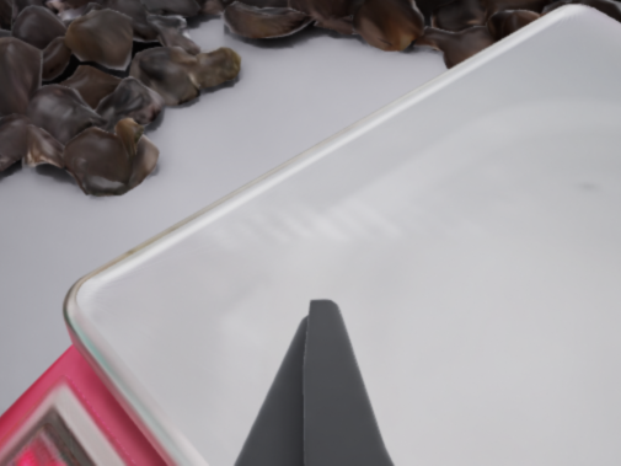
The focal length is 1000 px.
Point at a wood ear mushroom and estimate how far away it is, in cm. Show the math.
Location: (33, 156)
Endpoints: (27, 146), (63, 146)
Span in the image = 63 - 27 = 36 px
Real span ≈ 1.7 cm
Depth = focal length * real span / span in the image = 1000 * 1.7 / 36 = 47.2 cm
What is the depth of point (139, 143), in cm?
45.8
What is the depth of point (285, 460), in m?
0.097
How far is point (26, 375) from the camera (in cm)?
38.5
